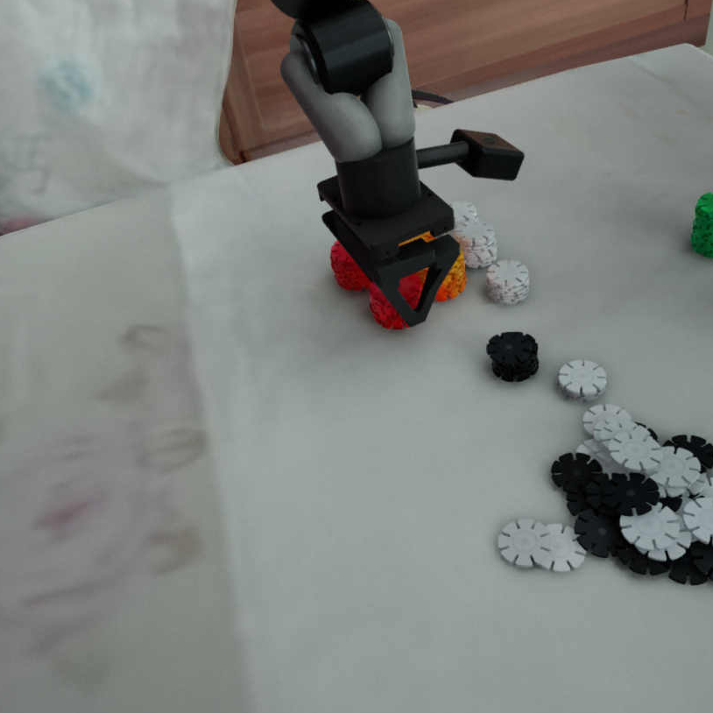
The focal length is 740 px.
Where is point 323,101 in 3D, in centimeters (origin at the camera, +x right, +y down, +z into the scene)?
(-2.1, -16.4, 47.6)

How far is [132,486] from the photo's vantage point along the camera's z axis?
0.528m

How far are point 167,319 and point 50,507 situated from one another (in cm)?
20.2

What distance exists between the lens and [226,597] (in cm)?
45.3

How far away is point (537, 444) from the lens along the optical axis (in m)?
0.499

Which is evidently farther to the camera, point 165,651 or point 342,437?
point 342,437

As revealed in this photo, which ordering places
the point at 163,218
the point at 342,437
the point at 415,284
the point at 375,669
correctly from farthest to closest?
the point at 163,218, the point at 415,284, the point at 342,437, the point at 375,669

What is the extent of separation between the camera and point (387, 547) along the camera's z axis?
0.460 meters

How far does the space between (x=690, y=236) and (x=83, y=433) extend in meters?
0.523

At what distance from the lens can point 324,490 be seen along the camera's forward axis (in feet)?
1.636

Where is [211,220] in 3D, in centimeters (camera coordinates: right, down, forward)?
(-15.1, -14.2, 76.9)

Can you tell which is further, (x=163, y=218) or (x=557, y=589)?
(x=163, y=218)

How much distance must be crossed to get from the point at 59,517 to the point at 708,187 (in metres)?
0.610

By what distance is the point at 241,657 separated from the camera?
1.390ft

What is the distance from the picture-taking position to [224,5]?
775 millimetres

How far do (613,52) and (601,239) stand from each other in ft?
4.557

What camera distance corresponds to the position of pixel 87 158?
2.680 feet

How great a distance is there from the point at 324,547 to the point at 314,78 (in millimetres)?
298

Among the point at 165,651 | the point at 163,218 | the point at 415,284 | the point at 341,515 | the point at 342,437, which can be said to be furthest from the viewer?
the point at 163,218

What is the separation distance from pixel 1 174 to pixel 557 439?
0.680 m

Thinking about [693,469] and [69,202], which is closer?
[693,469]

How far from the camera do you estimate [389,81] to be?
48.5 centimetres

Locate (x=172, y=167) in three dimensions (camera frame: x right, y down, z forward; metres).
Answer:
(-0.210, -0.214, 0.838)
